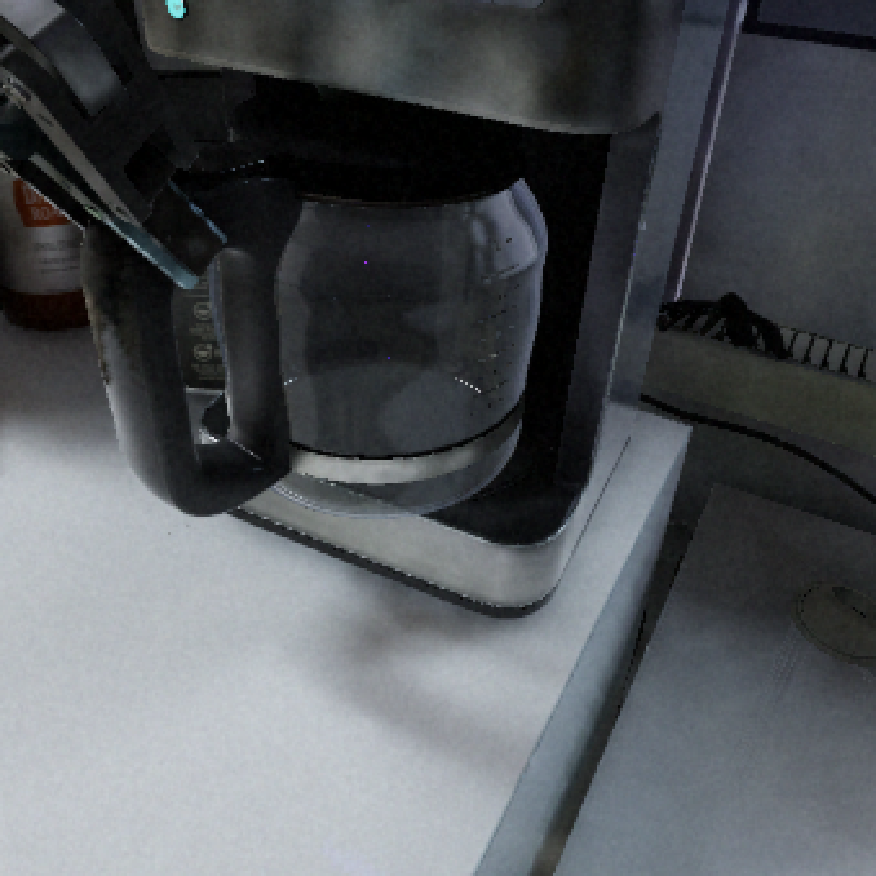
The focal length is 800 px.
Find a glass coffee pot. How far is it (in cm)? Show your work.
Pixel: (352, 241)
Edges: (85, 298), (539, 305)
Size in the image = √((539 - 85)² + (305 - 298)²) = 454 px
Real size ≈ 16.9 cm
Distance = focal length × real size / size in the image = 800 × 16.9 / 454 = 29.8 cm
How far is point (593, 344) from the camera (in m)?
0.35
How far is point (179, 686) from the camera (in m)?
0.34
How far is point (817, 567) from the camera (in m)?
0.61
